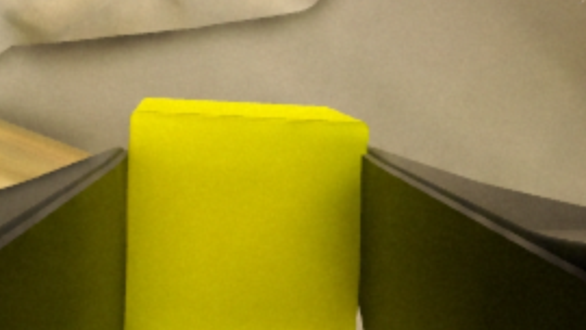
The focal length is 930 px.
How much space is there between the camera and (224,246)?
0.375ft

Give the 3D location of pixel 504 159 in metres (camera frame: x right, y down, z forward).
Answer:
(0.069, -0.002, 0.309)

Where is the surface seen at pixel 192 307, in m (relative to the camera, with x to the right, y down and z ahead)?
(-0.012, 0.017, 0.115)

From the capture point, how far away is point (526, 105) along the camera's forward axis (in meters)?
0.31

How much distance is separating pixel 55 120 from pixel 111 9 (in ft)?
0.14

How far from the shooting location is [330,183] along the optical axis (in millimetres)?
115

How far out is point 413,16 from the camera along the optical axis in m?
0.31

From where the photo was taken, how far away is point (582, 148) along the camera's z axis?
1.008 feet

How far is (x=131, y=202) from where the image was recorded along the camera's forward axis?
0.11m

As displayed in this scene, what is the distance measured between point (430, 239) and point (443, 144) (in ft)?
0.76

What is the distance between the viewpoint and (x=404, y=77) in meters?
0.31

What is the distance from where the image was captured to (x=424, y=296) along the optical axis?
85 millimetres

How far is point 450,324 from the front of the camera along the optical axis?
0.08 metres

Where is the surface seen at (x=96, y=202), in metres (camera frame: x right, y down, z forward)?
(-0.019, 0.004, 0.090)
